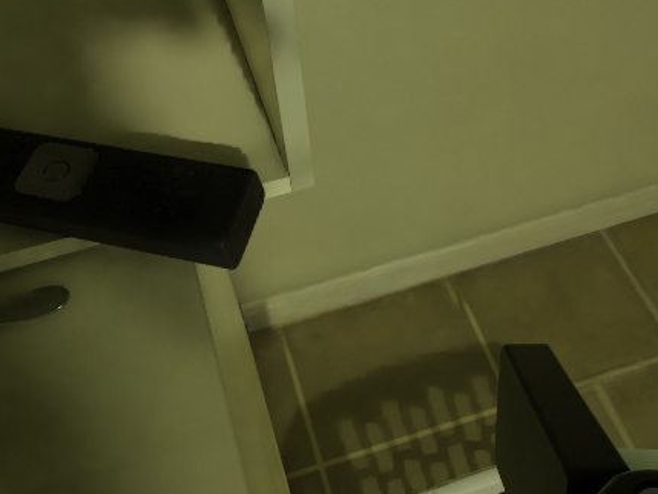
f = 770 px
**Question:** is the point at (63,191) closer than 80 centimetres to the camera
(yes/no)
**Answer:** yes

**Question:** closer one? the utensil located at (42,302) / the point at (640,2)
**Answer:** the utensil located at (42,302)

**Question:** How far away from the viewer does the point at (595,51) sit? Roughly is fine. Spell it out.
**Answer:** one hundred one centimetres

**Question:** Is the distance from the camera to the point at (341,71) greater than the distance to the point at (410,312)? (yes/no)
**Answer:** no

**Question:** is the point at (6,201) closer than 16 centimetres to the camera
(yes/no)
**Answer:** no

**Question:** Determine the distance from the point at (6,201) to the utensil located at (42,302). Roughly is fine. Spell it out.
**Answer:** five centimetres

